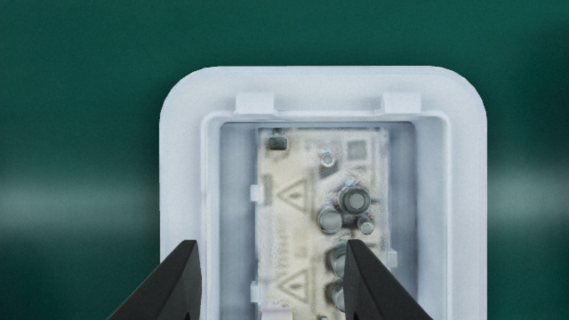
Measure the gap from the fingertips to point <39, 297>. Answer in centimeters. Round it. 12 cm
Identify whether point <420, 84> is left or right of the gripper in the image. Right
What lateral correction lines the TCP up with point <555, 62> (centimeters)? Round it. Right by 11 cm
